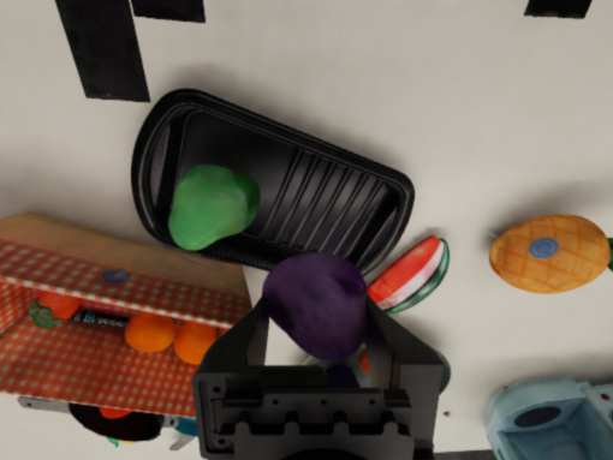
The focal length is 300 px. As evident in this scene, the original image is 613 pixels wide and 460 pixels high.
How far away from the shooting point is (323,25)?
22.6 cm

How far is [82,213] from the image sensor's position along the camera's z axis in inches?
11.92

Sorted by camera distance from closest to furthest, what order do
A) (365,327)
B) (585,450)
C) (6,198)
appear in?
1. (365,327)
2. (6,198)
3. (585,450)

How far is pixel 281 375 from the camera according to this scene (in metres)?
0.134

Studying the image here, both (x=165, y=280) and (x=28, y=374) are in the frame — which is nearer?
(x=165, y=280)

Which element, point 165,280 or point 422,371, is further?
point 165,280

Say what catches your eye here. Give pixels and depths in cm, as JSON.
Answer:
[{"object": "plush watermelon slice", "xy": [420, 282], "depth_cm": 33.8}, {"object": "small orange fruit toy", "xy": [144, 335], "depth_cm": 33.9}, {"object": "purple plush vegetable", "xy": [320, 310], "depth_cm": 17.8}, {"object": "pineapple plush toy", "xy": [530, 256], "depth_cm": 29.6}, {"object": "green pear plush toy", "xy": [210, 197], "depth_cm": 23.2}]

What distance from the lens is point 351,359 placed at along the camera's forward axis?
1.555ft

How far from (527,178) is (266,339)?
308 millimetres

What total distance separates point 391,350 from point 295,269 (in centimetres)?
7.3

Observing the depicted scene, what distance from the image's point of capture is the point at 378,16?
224 mm

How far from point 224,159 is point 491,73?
24.2 centimetres

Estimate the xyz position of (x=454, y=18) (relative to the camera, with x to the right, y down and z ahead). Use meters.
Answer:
(0.113, -0.161, 0.228)

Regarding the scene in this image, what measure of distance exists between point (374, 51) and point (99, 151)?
25.3 centimetres

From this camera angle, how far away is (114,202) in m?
0.298

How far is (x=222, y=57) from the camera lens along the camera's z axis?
0.765 feet

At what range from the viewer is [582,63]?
25.2cm

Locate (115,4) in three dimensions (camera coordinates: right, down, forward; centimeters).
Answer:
(-13.4, -15.9, 21.1)
